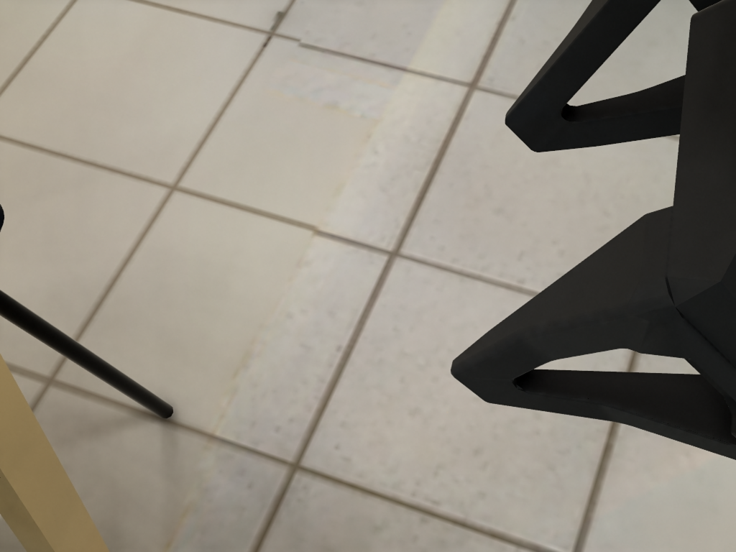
<question>Say the depth of the spot at (x=604, y=402). In meters, please. Round it.</question>
<answer>0.24 m</answer>
<question>Would you say the spot at (x=713, y=205) sits under 0.1 m away from the camera? Write 1 for yes and 0 for no.</question>
<answer>0</answer>
<question>Which object has the greater depth, the thin black rod @ (x=138, y=390) or the spot at (x=522, y=346)?</question>
<answer>the thin black rod @ (x=138, y=390)</answer>
<question>nearer the camera? the spot at (x=635, y=400) or the spot at (x=548, y=130)</question>
<answer>the spot at (x=635, y=400)</answer>
